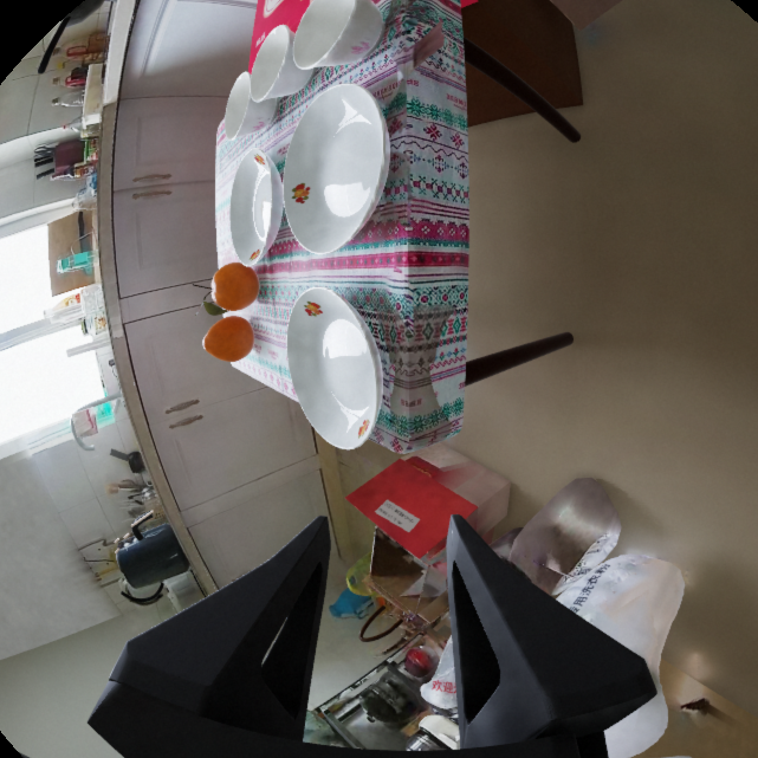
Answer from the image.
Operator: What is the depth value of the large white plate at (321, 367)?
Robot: 0.431 metres
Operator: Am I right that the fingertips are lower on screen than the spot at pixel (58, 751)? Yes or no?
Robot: No
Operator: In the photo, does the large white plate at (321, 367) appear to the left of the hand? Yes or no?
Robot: Yes
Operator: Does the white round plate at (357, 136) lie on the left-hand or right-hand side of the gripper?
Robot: Left
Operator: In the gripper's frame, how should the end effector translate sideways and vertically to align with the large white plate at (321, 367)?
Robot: Left 0.100 metres; down 0.056 metres
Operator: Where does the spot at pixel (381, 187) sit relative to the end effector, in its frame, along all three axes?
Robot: Left 0.015 metres; up 0.136 metres; forward 0.219 metres
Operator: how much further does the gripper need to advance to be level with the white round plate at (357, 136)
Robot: 0.278 metres
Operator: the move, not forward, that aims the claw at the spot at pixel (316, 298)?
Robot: Left 0.092 metres; up 0.033 metres
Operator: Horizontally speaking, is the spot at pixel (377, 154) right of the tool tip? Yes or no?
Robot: No
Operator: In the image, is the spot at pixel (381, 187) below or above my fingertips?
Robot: Above
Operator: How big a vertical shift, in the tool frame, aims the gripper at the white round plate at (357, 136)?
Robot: Up 0.203 metres
